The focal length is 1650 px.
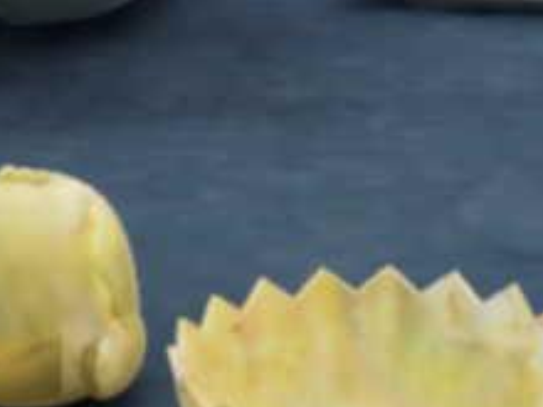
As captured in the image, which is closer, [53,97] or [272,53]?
[53,97]

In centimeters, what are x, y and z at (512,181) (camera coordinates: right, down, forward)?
(4.7, -0.4, 32.2)

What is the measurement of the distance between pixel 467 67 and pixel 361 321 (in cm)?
21.5

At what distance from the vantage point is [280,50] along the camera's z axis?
43.5 cm

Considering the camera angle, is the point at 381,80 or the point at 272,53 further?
the point at 272,53

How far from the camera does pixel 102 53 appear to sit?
435mm

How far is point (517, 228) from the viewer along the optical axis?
296 mm

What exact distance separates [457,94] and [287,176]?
0.075m

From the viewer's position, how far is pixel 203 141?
0.352 metres

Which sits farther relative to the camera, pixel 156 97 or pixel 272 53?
pixel 272 53

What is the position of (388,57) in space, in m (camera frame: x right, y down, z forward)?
(0.030, -0.037, 0.425)

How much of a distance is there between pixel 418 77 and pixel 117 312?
0.645 ft

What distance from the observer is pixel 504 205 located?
30.8 centimetres

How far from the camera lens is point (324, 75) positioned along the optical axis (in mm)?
408

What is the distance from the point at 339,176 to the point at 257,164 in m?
0.019

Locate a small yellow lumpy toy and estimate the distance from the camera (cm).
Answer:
(33, 302), 21.4 cm

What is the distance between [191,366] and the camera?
0.621 ft

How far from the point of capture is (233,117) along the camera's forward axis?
371 mm
